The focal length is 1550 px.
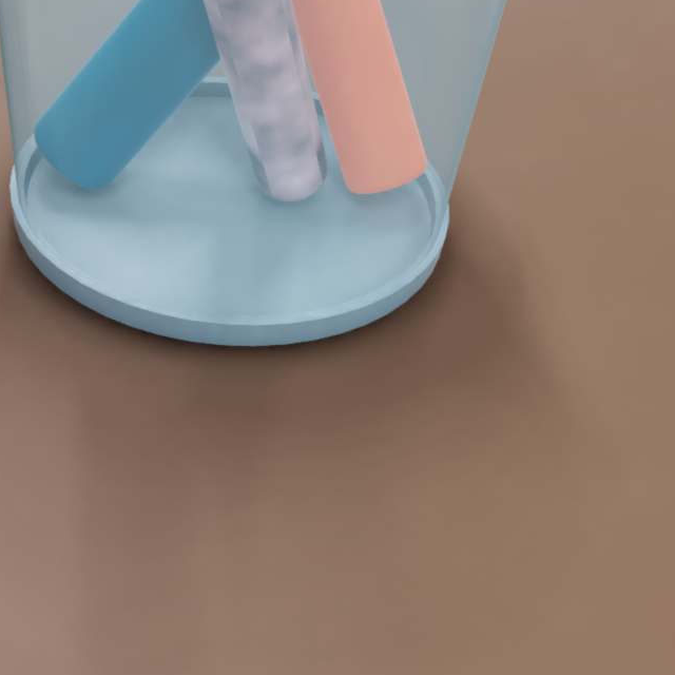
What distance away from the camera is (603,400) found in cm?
25.4

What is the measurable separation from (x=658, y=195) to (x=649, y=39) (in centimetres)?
6.7

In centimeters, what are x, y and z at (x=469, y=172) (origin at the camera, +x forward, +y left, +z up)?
(30.4, -2.6, 3.2)

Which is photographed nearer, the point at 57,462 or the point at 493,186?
the point at 57,462

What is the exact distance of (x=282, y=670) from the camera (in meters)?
0.205

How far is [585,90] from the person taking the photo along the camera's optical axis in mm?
334

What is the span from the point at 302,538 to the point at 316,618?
0.048ft

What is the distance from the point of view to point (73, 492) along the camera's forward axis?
0.739 feet

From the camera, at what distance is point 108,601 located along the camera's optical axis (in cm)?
21.0

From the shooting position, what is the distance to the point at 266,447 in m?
0.237

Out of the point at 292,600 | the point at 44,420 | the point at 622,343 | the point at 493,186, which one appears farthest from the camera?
the point at 493,186

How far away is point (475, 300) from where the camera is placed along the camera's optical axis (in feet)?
0.891

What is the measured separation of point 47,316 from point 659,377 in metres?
0.102

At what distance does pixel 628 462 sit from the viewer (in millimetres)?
243

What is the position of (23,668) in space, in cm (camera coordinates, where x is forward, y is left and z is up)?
(20.0, 4.0, -4.2)

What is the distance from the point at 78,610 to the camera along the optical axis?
208 millimetres

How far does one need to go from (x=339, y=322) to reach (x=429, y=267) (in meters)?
0.023

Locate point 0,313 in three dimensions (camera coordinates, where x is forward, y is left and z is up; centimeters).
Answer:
(25.4, 5.5, 0.4)

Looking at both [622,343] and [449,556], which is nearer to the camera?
[449,556]

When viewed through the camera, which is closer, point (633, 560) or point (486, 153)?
point (633, 560)

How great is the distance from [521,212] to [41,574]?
12.5 cm

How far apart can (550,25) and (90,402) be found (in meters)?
0.167

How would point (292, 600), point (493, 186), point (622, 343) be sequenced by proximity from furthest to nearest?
1. point (493, 186)
2. point (622, 343)
3. point (292, 600)
